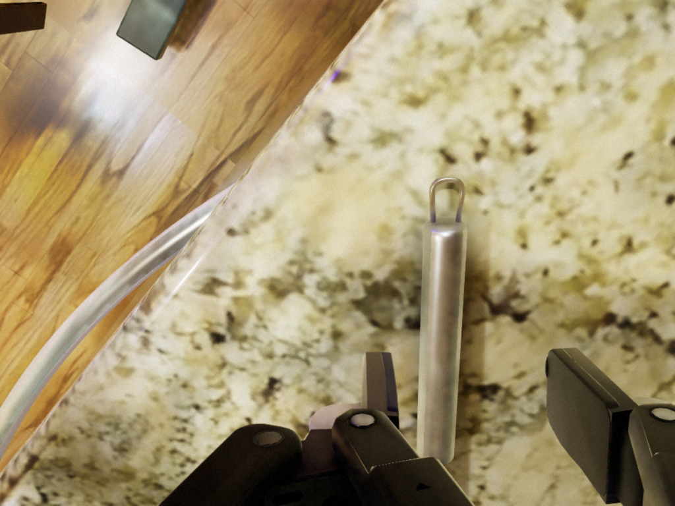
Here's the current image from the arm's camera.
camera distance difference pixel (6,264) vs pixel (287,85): 16.7 cm
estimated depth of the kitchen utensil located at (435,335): 25.9 cm
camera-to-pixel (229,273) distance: 27.2 cm
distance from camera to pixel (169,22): 100.3 cm
